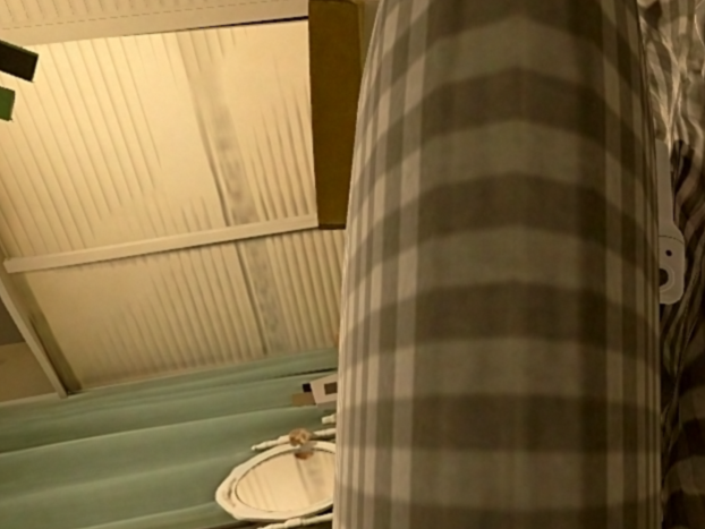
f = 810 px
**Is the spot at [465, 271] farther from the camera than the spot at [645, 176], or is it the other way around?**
spot at [645, 176]

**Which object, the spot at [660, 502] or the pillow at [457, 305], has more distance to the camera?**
spot at [660, 502]

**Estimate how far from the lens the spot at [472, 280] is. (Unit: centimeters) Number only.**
15.6

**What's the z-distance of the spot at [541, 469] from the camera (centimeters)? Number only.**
14.4

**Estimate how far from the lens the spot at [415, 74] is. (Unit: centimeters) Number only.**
18.4

